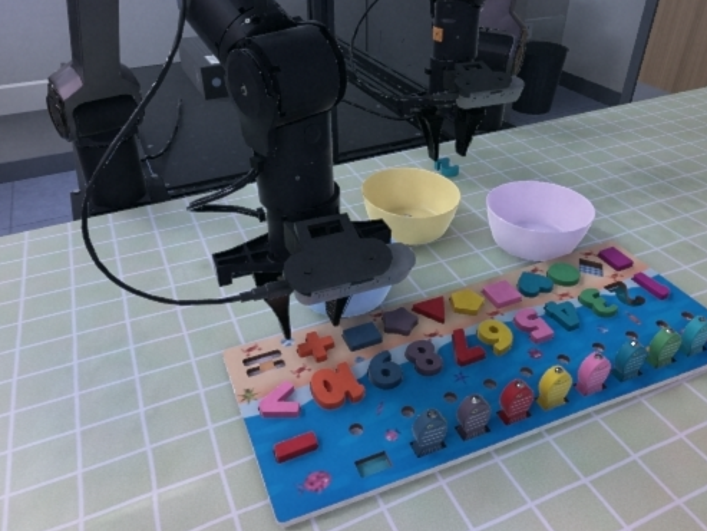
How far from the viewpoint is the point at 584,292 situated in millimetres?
559

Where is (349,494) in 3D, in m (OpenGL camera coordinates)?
(-0.003, -0.158, -0.395)

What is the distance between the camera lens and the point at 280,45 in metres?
0.343

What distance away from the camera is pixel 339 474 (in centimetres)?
40.7

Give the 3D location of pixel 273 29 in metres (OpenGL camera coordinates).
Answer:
(-0.054, 0.159, -0.377)

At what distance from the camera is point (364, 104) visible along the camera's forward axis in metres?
1.157

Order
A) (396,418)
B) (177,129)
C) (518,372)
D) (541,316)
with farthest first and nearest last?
1. (177,129)
2. (541,316)
3. (518,372)
4. (396,418)

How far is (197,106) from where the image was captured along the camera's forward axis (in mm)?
1151

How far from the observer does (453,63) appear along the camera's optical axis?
2.299 feet

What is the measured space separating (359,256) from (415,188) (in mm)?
359

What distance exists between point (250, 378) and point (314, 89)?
25.1 cm

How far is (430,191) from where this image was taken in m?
0.709

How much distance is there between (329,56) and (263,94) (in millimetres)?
52

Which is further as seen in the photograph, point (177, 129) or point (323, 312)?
point (177, 129)

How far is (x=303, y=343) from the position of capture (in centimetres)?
50.7

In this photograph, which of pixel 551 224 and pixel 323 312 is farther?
pixel 551 224

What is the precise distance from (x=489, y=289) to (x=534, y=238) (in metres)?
0.082
